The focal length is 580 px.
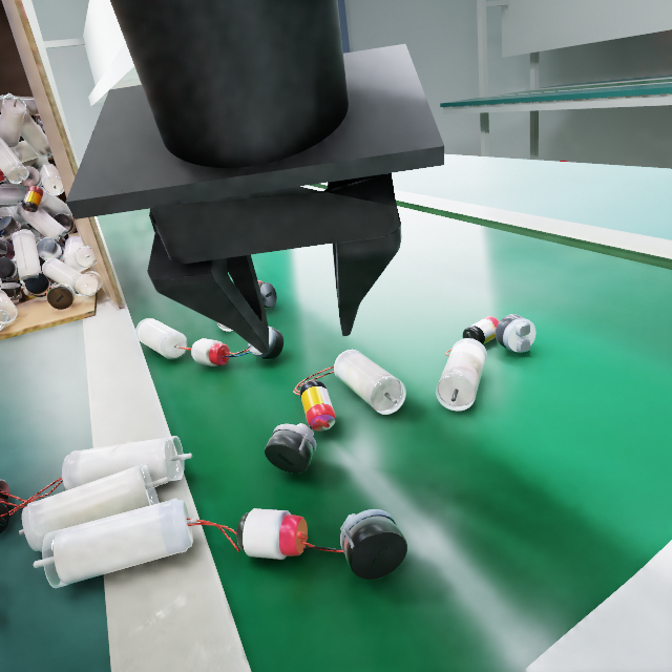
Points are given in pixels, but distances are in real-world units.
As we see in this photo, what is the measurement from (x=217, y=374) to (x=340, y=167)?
10.22 inches

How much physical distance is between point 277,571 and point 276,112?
163 mm

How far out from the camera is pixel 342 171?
0.511 ft

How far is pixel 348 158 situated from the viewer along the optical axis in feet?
0.505

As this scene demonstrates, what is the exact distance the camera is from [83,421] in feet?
1.140

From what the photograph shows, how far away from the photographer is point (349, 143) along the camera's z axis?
15.9cm

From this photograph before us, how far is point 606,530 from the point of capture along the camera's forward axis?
21.8cm

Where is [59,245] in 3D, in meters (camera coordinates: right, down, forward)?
(-0.300, -0.098, 0.631)

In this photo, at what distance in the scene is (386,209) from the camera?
168 millimetres

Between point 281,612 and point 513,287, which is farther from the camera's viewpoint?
point 513,287

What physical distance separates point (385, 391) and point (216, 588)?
0.138m

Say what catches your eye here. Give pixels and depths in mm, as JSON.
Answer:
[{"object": "wired tube assembly", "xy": [167, 340], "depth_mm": 412}]

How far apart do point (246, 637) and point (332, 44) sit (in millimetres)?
184

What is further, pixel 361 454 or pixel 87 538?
pixel 361 454

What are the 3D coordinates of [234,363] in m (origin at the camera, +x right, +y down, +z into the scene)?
(-0.070, 0.019, 0.404)

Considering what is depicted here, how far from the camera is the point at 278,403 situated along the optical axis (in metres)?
0.342

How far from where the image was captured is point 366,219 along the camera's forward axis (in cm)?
17.1

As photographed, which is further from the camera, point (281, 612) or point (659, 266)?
point (659, 266)
